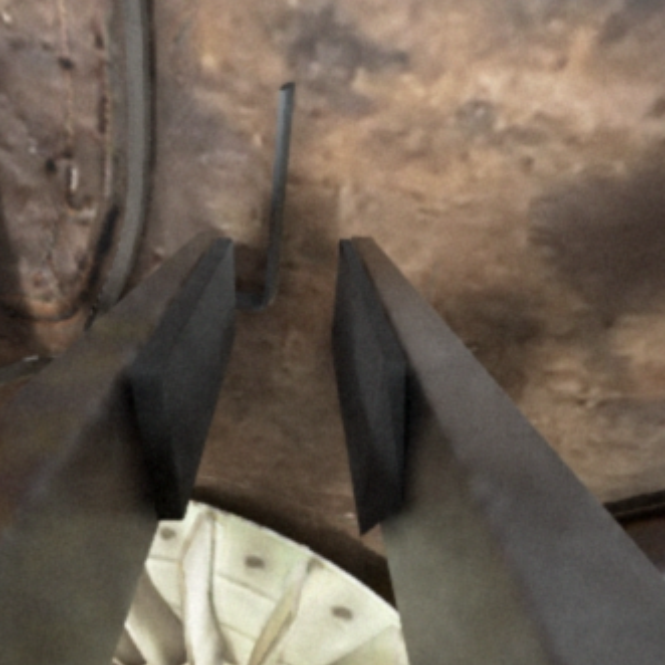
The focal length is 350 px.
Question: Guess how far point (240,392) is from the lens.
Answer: 144 mm

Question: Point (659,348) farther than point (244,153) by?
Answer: 34 mm

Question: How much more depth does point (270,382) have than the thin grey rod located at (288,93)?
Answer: 57 mm

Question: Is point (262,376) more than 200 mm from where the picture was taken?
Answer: no

